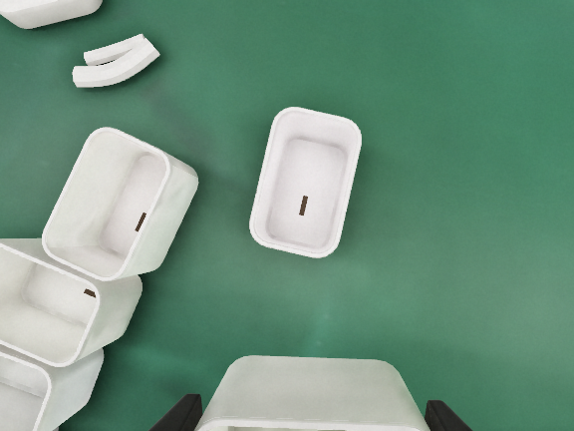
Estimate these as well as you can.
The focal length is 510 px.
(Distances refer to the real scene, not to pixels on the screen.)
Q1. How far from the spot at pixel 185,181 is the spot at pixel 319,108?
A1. I'd say 2.4 inches.

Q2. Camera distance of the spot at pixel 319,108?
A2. Depth: 8.0 inches.

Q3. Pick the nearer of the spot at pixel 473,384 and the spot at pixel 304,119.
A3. It looks like the spot at pixel 304,119 is nearer.

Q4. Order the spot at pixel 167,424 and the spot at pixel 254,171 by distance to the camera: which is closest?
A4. I'd say the spot at pixel 167,424.

